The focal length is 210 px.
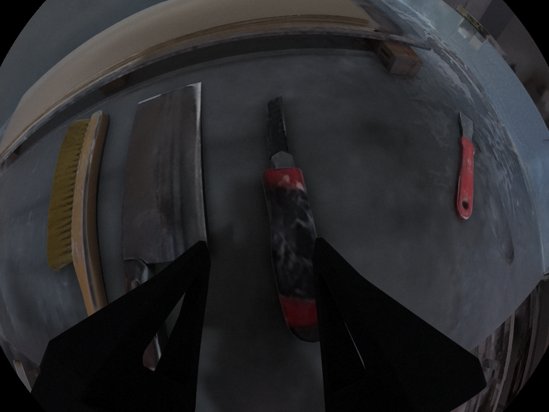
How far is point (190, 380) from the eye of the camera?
0.192 feet

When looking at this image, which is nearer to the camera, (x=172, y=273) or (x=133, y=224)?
(x=172, y=273)

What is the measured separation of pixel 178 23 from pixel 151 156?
0.722 feet

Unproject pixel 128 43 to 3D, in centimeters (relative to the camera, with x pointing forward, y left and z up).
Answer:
(20.7, 23.0, 25.5)

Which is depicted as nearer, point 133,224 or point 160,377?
point 160,377

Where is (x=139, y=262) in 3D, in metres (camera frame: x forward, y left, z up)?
(0.157, 0.120, -0.050)

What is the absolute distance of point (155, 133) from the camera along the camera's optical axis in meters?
0.203

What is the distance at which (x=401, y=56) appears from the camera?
20.1 centimetres

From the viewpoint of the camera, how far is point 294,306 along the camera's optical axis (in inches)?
5.65

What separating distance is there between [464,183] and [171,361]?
0.303m

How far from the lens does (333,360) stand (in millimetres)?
62

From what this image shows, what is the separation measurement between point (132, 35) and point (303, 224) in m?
0.400

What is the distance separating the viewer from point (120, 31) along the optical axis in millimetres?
230

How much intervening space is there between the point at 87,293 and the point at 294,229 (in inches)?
8.71

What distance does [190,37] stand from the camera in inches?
8.06

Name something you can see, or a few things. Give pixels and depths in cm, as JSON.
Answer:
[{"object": "red handled scraper", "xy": [460, 197], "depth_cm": 17.4}, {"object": "small wooden block", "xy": [403, 56], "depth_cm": 20.1}, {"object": "knife", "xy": [289, 179], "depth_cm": 17.1}, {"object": "yellow bristle brush", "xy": [72, 206], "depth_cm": 17.2}, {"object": "steel cleaver", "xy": [149, 233], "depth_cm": 17.0}, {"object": "long cream slab", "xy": [118, 36], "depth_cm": 22.4}]

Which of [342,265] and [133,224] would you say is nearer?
[342,265]

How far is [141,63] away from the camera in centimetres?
19.9
